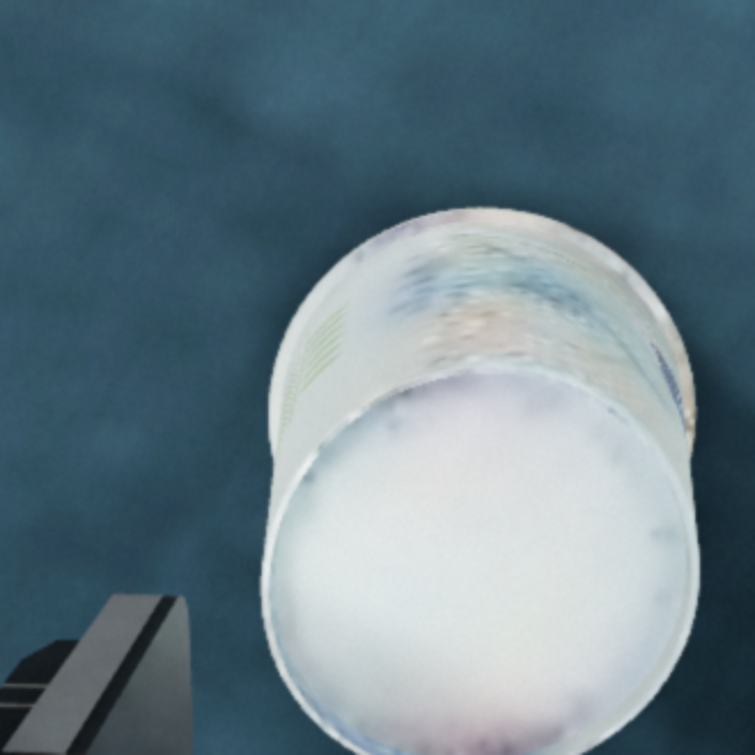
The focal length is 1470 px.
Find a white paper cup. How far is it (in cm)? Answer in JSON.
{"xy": [551, 597], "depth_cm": 18.1}
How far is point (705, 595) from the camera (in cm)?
26.8
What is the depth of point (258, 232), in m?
0.25
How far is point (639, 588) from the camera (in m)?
0.18
